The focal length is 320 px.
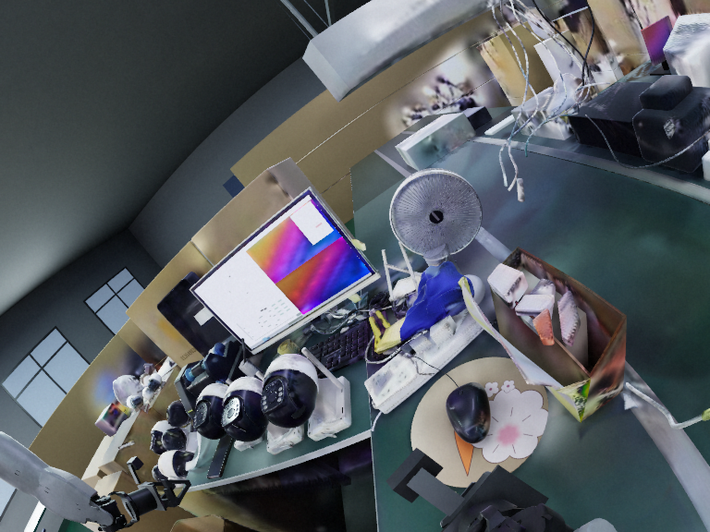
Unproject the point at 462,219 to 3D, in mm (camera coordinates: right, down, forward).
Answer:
(200, -87, 560)

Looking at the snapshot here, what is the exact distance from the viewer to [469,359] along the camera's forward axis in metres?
0.522

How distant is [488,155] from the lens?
124.1 cm

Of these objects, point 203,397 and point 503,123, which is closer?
point 203,397

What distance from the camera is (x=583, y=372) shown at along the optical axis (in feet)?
0.868

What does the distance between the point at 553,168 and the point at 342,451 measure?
5.052 ft

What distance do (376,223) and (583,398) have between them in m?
1.250

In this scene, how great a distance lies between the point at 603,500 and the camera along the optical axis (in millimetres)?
204

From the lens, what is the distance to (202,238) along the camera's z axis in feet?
3.312

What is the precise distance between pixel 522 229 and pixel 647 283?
37.2cm

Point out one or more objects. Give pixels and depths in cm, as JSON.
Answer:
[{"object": "white desk fan", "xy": [449, 222], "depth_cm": 56.7}, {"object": "monitor", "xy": [270, 296], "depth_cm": 85.4}, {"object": "open box", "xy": [561, 380], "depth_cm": 32.9}]

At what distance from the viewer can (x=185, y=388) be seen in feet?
2.929

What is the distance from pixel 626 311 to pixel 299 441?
67.5 cm

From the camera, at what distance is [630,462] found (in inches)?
8.39

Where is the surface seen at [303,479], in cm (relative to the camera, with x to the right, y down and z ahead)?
(-21.1, 88.2, 108.9)

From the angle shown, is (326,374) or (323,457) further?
(323,457)

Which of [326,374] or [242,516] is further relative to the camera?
[242,516]

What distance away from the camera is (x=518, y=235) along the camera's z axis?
0.704m
